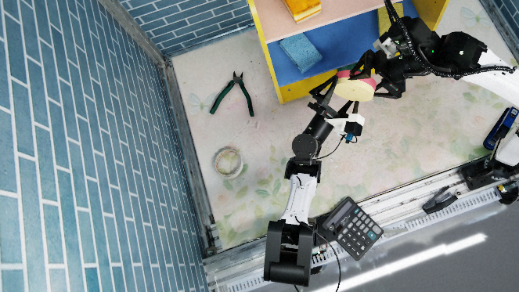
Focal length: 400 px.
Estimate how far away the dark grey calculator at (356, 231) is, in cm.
114.0
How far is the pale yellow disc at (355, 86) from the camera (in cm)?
94.4
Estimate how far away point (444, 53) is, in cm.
76.9
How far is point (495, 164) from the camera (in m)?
1.081
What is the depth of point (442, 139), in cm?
125.0
